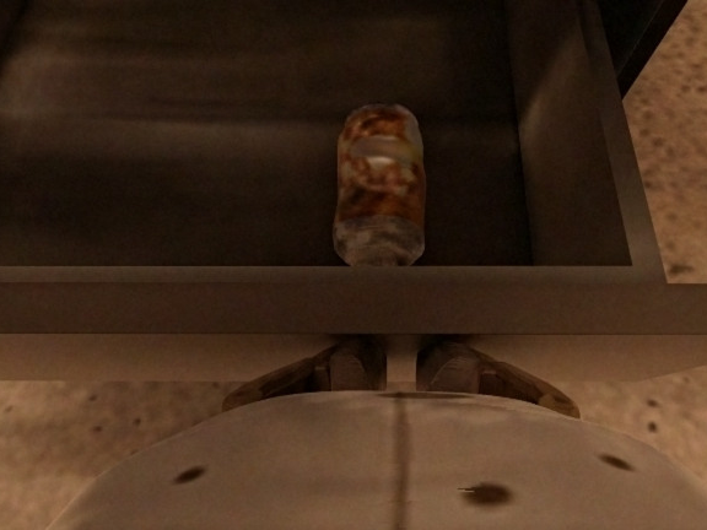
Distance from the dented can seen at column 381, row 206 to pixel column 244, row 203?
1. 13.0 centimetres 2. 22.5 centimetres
1

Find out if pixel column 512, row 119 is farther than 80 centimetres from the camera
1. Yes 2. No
2

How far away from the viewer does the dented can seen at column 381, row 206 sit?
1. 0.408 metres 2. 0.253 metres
2

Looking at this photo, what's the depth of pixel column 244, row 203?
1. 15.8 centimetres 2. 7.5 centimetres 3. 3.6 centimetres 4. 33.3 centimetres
4

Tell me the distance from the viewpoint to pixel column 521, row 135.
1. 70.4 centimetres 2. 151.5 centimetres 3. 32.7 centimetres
3

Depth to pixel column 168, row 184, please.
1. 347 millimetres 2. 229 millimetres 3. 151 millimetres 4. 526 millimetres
1

